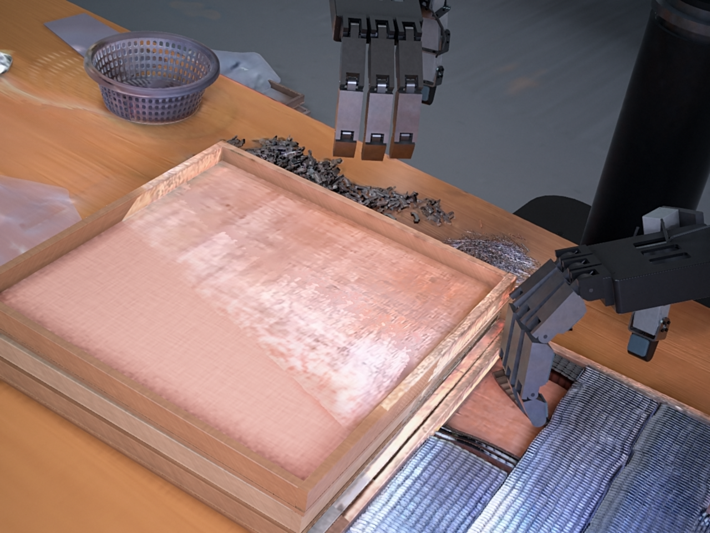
I wonder if the surface at [191, 181] is further away from the camera than the empty wooden tray at [264, 325]. Return JSON.
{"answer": true}
Could you check which is nearer to the camera, the round perforated container at [143, 109] or the surface at [642, 491]? Return JSON.
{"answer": "surface at [642, 491]"}
How far does the surface at [209, 497] lie from the point of view of this shot? (Unit: centimetres) Roughly is fine. Return JSON.
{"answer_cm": 95}
Would you say the surface at [476, 179] or the surface at [267, 265] is farther from the camera? Return JSON.
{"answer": "surface at [476, 179]"}
How much distance separates the camera from the surface at [654, 222]? (Unit: centimetres) Roughly is fine. Return JSON.
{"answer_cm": 108}
